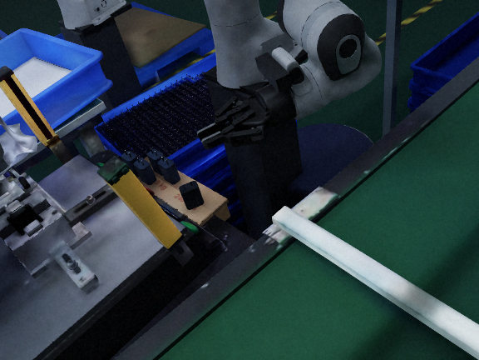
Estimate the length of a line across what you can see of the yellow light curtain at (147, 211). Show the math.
True span ~ 3.4 cm
Opposite edges: (138, 219), (157, 203)
Span in pixels = sqrt((157 - 138)**2 + (219 - 203)**2) = 25 px
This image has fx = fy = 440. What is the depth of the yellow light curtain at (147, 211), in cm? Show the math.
Distance from the camera = focal length * true span / span in pixels = 440 * 3.4 / 25 = 59.8 cm
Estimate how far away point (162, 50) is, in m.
2.789
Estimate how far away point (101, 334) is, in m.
0.662
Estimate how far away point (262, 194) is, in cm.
120.7
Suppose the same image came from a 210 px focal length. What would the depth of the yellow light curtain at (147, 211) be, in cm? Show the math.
Distance from the camera = focal length * true span / span in pixels = 210 * 3.4 / 25 = 28.6 cm
